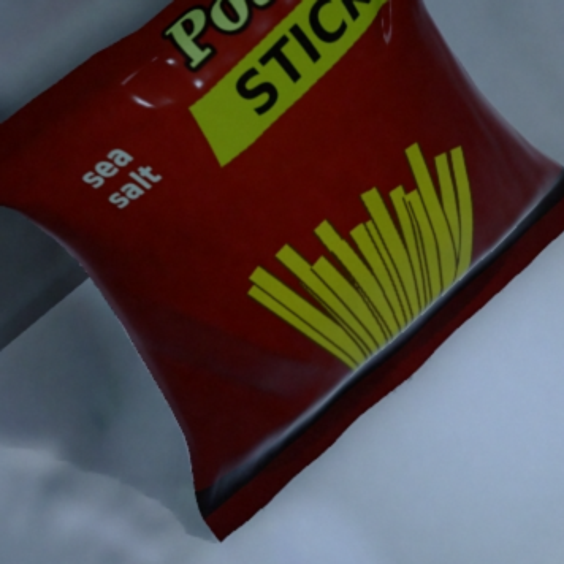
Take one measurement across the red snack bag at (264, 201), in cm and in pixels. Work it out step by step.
Physical size ≈ 11.4 cm
Edges: (121, 324), (449, 45)
Apparent size = √((449 − 121)² + (324 − 45)²) = 431 px
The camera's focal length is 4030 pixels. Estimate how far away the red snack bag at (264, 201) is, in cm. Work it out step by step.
Distance from the camera = focal length × physical size ÷ apparent size = 4030 × 11.4 ÷ 431 = 106.6 cm
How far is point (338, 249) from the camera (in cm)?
105.8
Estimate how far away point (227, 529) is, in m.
1.10
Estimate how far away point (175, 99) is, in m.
1.03
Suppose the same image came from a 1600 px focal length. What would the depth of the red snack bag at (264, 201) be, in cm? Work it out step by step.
Distance from the camera = focal length × physical size ÷ apparent size = 1600 × 11.4 ÷ 431 = 42.3 cm
